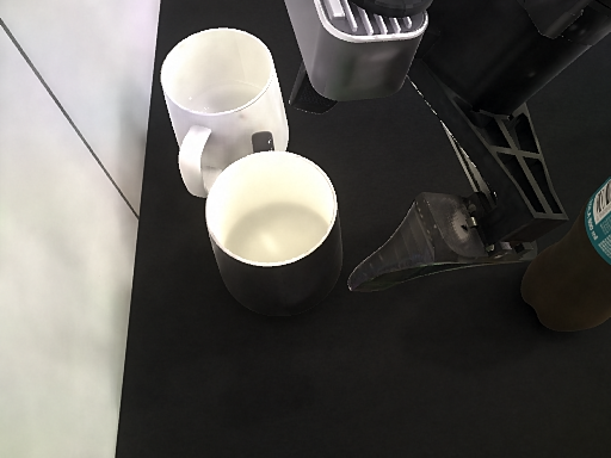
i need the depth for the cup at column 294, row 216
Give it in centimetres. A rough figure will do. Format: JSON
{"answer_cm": 41}
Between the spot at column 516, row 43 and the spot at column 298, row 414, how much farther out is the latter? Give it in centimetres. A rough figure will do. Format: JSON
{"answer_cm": 20}
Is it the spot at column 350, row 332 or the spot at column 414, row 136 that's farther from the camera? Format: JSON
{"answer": "spot at column 414, row 136"}
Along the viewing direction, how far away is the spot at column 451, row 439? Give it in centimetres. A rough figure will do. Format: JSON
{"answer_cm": 35}
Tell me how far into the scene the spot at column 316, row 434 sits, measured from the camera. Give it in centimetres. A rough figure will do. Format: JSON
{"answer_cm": 35}
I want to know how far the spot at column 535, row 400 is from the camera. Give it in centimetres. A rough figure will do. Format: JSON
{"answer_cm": 35}
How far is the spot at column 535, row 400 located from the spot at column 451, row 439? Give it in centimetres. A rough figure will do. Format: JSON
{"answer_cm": 6}
